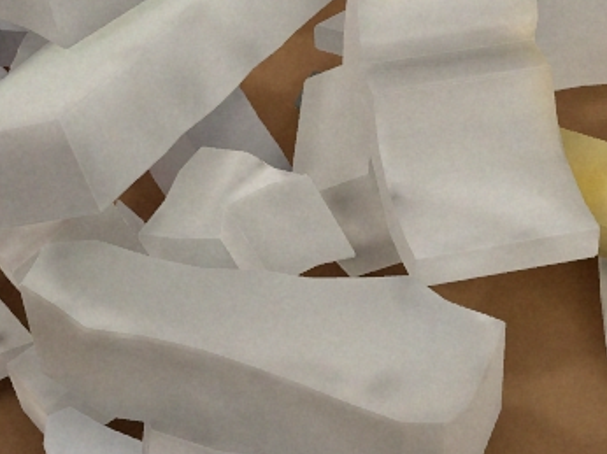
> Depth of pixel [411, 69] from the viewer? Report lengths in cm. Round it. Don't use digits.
thirty-two centimetres
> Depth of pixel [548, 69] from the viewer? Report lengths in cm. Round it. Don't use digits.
thirty-two centimetres
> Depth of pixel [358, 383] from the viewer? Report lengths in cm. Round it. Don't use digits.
twenty-nine centimetres
